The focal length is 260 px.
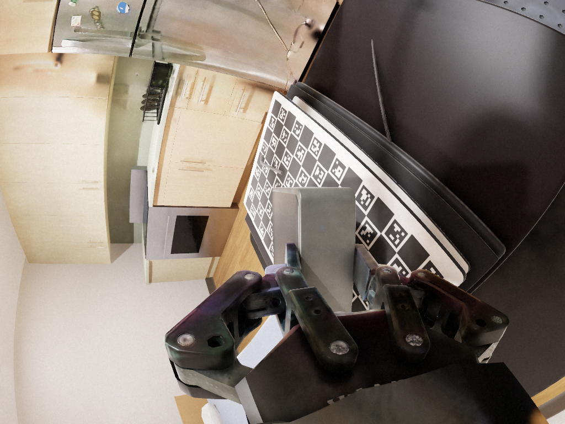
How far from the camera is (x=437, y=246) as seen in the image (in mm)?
142

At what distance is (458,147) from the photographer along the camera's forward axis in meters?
0.182

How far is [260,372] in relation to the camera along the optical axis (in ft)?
0.208

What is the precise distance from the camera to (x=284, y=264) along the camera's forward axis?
0.139 meters

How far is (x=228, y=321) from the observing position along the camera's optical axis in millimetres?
89

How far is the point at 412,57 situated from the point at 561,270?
0.276m

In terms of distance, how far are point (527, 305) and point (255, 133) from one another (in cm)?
200.6

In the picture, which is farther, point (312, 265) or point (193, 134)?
point (193, 134)

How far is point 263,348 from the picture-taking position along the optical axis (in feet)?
3.290

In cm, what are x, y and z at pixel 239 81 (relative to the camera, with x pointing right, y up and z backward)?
(-29.9, 91.0, -161.2)

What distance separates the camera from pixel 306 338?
76 mm

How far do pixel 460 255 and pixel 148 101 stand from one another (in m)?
2.052

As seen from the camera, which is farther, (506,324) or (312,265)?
(312,265)

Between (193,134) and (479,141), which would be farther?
(193,134)

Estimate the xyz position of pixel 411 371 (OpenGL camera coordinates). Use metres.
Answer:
(0.039, -0.048, -0.060)

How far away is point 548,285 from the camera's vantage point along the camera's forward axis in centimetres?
15.4

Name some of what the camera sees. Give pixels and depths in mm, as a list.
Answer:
- dish rack (159, 81): 1374 mm
